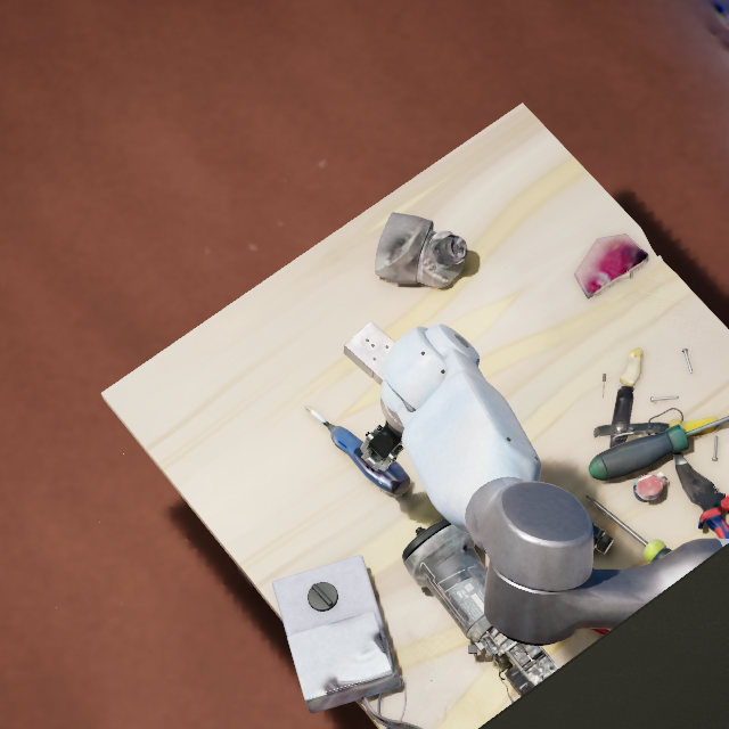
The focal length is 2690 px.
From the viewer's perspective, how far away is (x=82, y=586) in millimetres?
3594

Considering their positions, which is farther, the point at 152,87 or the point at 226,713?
the point at 152,87

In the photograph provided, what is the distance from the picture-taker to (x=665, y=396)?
3.061 m

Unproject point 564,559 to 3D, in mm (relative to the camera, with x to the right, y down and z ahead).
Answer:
(173, 169, 2329)

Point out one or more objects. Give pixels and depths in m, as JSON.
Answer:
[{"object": "flat magenta slab", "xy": [594, 272], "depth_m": 3.137}, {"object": "grey housing", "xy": [396, 256], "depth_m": 3.116}, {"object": "grey box", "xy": [338, 619], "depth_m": 2.943}]

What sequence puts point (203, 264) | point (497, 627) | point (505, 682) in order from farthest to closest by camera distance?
1. point (203, 264)
2. point (505, 682)
3. point (497, 627)

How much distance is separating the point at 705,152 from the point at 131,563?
99.3cm

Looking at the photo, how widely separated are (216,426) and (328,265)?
0.243m

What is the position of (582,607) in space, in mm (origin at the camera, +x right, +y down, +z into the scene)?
(191, 213, 2351)

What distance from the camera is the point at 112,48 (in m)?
3.992

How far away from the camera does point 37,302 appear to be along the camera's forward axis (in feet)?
12.483

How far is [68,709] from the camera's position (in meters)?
3.514

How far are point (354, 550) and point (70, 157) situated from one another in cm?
110.7

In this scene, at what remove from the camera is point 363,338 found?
274.5 cm

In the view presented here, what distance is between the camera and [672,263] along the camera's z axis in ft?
12.193

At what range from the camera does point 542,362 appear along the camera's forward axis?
3.104 meters

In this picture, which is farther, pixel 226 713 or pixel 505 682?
pixel 226 713

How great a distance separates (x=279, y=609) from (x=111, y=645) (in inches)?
25.41
